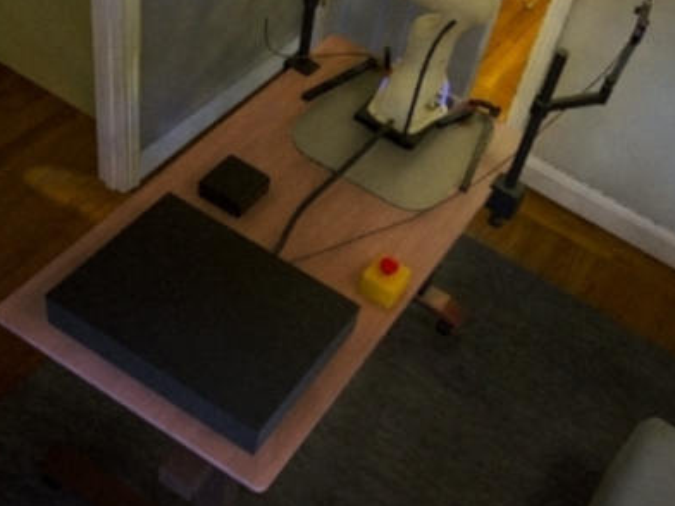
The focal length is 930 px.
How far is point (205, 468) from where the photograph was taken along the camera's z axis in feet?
5.584

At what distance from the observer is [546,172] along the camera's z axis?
3.354m

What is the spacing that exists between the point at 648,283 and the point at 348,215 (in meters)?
1.553

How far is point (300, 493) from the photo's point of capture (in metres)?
2.527

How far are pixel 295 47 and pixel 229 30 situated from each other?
21.83 inches

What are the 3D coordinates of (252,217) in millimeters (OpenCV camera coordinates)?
(-188, -79, 2077)

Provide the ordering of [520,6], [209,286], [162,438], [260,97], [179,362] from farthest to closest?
1. [520,6]
2. [162,438]
3. [260,97]
4. [209,286]
5. [179,362]

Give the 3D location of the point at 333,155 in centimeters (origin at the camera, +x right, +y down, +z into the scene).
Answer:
(-1.0, -23.5, 223.6)

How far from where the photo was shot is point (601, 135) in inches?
123.45

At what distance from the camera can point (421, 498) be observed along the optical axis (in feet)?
8.417

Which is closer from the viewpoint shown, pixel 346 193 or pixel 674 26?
pixel 346 193

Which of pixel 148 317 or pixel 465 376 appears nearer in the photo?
pixel 148 317

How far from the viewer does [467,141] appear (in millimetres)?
2346

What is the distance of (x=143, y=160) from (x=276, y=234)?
1.204 meters

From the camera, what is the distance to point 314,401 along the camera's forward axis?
1799 mm

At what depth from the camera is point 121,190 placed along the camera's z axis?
10.227 ft

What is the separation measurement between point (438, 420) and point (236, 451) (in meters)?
1.135

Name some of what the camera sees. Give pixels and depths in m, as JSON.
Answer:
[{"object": "emergency stop button", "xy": [386, 277], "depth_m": 1.945}, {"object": "small black box", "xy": [236, 198], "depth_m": 2.035}]
